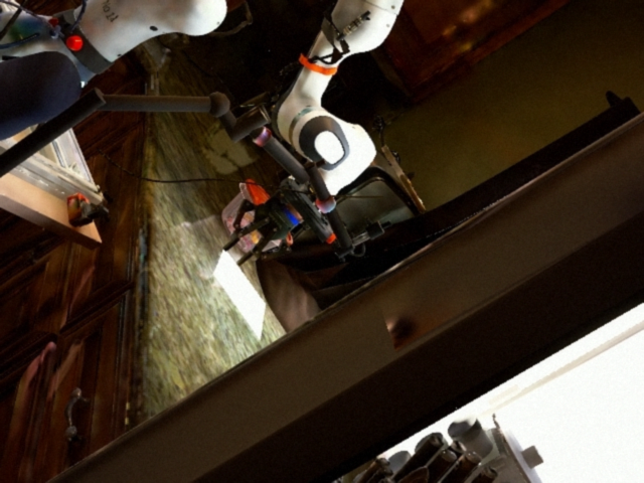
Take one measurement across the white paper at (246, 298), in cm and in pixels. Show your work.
Actual span ≈ 15.0 cm
Opposite edges: (219, 260), (262, 321)
Span in pixels = √((262 − 219)² + (321 − 260)²) = 75 px
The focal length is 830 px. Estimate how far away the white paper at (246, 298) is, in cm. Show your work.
Distance from the camera = focal length × actual span ÷ span in pixels = 830 × 15.0 ÷ 75 = 166.0 cm
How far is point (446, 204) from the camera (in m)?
1.954
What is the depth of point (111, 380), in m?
1.144
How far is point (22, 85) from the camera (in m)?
1.143
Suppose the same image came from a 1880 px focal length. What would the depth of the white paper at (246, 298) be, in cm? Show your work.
Distance from the camera = focal length × actual span ÷ span in pixels = 1880 × 15.0 ÷ 75 = 376.0 cm
